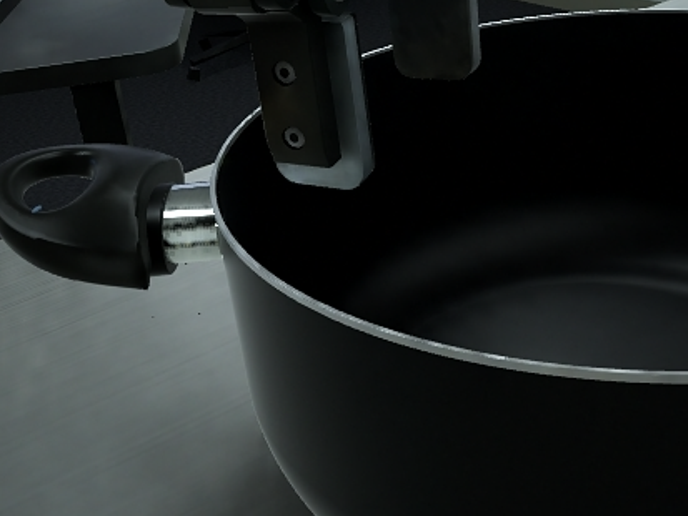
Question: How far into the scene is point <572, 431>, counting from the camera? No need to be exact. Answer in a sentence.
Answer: The camera is separated from point <572, 431> by 20 cm.

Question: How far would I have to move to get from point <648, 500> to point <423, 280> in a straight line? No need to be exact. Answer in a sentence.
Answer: The segment joining point <648, 500> and point <423, 280> has a length of 22 cm.

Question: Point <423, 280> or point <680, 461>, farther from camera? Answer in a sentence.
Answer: Measured from the camera, the farther of point <423, 280> and point <680, 461> is point <423, 280>.

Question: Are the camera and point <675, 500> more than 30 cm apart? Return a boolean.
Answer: False

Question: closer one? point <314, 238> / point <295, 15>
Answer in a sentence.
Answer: Between point <314, 238> and point <295, 15>, the one that comes first in depth is point <295, 15>.

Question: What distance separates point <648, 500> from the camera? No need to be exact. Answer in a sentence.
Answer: The z-distance from the camera to point <648, 500> is 21 cm.

